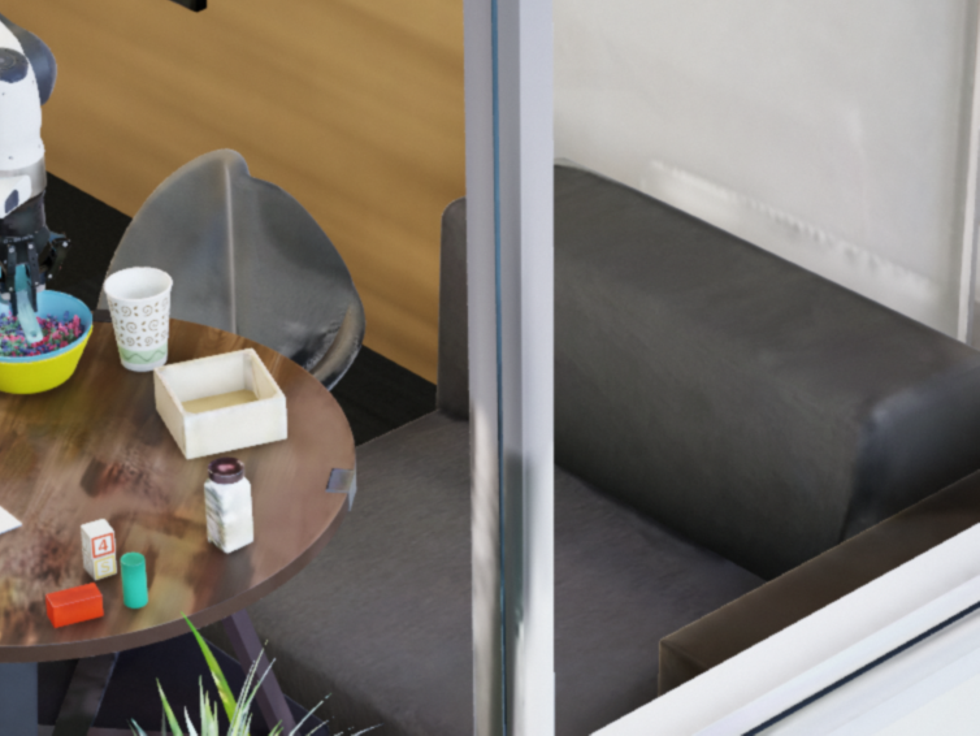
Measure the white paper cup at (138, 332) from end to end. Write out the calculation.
Actual size ~ 13.4 cm
Opposite edges: (138, 266), (138, 371)
Size in the image = 371 - 266 = 105 px
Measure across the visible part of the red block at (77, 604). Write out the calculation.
Actual size ~ 6.7 cm
Opposite edges: (46, 612), (102, 598)
Size in the image = sqrt((102 - 46)**2 + (612 - 598)**2) = 58 px
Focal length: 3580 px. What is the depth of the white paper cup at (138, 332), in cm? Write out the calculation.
Depth = focal length * actual size / size in the image = 3580 * 13.4 / 105 = 456.9 cm
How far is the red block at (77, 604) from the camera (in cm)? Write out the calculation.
Depth = focal length * actual size / size in the image = 3580 * 6.7 / 58 = 413.6 cm
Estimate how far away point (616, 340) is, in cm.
534.1
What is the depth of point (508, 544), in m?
3.730
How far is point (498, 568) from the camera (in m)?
3.761
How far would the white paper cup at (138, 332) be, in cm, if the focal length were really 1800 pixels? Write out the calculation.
Depth = focal length * actual size / size in the image = 1800 * 13.4 / 105 = 229.7 cm
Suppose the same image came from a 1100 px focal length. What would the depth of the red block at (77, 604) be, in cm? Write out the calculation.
Depth = focal length * actual size / size in the image = 1100 * 6.7 / 58 = 127.1 cm
